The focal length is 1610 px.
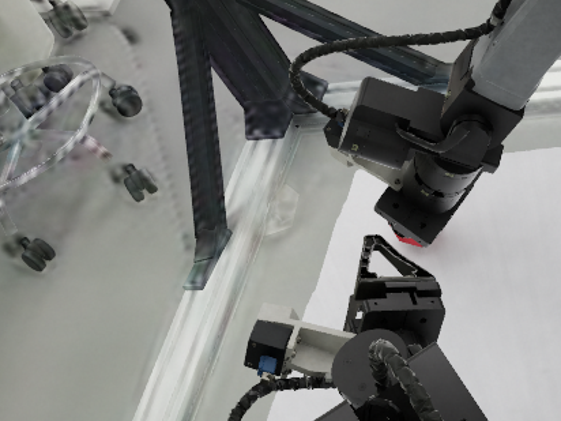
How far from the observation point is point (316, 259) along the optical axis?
2575 millimetres

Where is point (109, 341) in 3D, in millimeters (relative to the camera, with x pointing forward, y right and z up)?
(2674, -284, -217)

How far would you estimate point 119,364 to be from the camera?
8.606 feet

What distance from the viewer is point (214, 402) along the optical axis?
8.072 feet

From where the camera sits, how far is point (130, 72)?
320.9cm

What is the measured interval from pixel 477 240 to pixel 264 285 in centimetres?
104.1

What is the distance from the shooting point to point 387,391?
0.941m

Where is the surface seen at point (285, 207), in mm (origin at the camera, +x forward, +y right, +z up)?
(2687, 8, 5)

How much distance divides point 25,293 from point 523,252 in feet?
4.940

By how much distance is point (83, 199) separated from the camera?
2985 mm

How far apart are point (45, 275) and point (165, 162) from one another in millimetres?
300

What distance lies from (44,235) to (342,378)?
1.918m

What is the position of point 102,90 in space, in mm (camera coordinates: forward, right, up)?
(3210, -354, 238)

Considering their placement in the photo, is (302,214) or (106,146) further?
(106,146)

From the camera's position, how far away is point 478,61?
1.323 m

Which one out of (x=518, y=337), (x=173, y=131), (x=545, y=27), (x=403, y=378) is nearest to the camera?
(x=403, y=378)

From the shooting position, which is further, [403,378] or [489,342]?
[489,342]

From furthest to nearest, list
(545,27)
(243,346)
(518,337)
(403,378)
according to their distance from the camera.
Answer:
(243,346) → (518,337) → (545,27) → (403,378)

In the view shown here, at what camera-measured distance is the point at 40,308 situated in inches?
111.08

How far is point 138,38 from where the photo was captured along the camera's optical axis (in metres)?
3.282

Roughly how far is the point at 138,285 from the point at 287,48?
1.873 ft

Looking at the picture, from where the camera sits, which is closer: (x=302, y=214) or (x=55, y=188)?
(x=302, y=214)

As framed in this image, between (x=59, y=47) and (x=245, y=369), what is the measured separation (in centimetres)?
117.5
